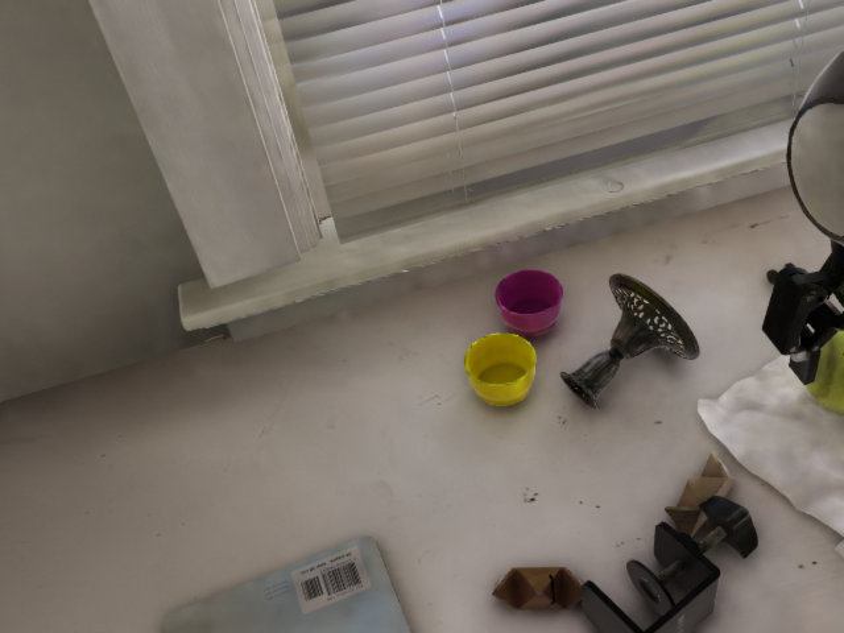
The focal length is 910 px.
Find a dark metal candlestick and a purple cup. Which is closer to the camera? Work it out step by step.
Dark metal candlestick: pixel (634, 336), depth ≈ 72.2 cm
Purple cup: pixel (525, 306), depth ≈ 82.9 cm
Compare the depths: 72.2 < 82.9
Closer: dark metal candlestick
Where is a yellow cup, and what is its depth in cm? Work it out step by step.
Position in the image: (492, 376)
Edges: (500, 333), (500, 405)
Span in the image = 405 - 333 = 72 px
Actual span ≈ 6.1 cm
Depth = focal length · actual span / span in the image = 910 · 6.1 / 72 = 77.1 cm
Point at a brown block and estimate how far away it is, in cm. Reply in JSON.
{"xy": [722, 478], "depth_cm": 65.1}
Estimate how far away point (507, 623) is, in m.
0.620
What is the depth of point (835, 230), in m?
0.420
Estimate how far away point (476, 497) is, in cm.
69.6
